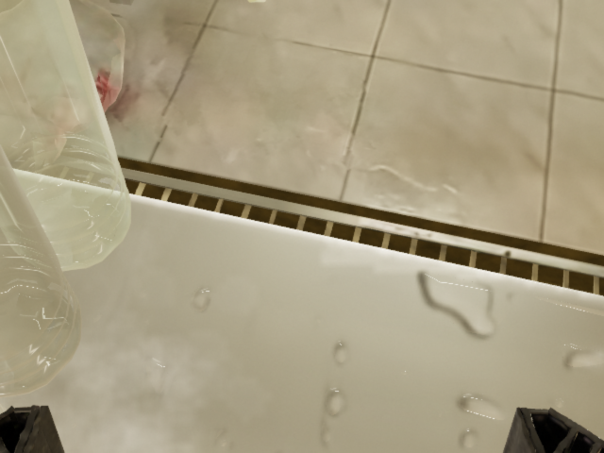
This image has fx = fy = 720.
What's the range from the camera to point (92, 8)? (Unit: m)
1.528
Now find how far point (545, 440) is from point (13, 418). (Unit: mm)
88
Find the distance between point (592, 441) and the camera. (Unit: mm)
113
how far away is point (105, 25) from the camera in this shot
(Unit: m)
1.502
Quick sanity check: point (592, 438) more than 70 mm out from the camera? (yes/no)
Yes.
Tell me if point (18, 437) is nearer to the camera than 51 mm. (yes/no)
No.
